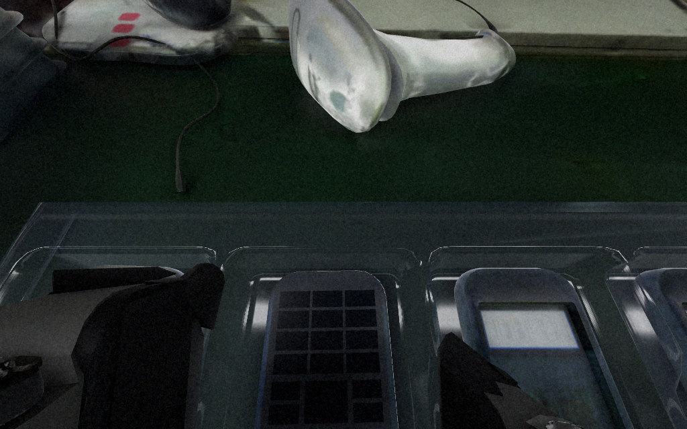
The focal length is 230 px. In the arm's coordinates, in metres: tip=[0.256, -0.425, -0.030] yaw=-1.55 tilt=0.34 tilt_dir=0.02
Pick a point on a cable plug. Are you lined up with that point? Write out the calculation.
Cable plug: at (180, 186)
Going straight down, the gripper lands at: (330, 351)
Offset right in the picture ≈ -0.093 m
Offset up in the picture ≈ 0.086 m
Picture right, in the arm's axes = (cos(yaw), sin(yaw)) = (cos(-1.55), sin(-1.55)) = (0.021, -1.000)
Picture up, in the arm's axes = (-sin(yaw), cos(yaw)) = (1.000, 0.021)
Move = offset right × picture right + offset up × picture up = -0.093 × (0.021, -1.000) + 0.086 × (1.000, 0.021) = (0.084, 0.095) m
Target = tip + move = (0.256, -0.425) + (0.084, 0.095) = (0.340, -0.330) m
Length of the move = √(0.084² + 0.095²) = 0.127 m
Lined up (within 0.02 m)? 0.127 ≥ 0.02, so no
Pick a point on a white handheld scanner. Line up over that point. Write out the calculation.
White handheld scanner: at (358, 86)
Going straight down, the gripper lands at: (330, 351)
Offset right in the picture ≈ 0.015 m
Offset up in the picture ≈ 0.132 m
Picture right, in the arm's axes = (cos(yaw), sin(yaw)) = (cos(-1.55), sin(-1.55)) = (0.021, -1.000)
Picture up, in the arm's axes = (-sin(yaw), cos(yaw)) = (1.000, 0.021)
Move = offset right × picture right + offset up × picture up = 0.015 × (0.021, -1.000) + 0.132 × (1.000, 0.021) = (0.132, -0.012) m
Target = tip + move = (0.256, -0.425) + (0.132, -0.012) = (0.388, -0.437) m
Length of the move = √(0.132² + (-0.012)²) = 0.133 m
Lined up before the move (within 0.02 m)? 0.133 ≥ 0.02, so no
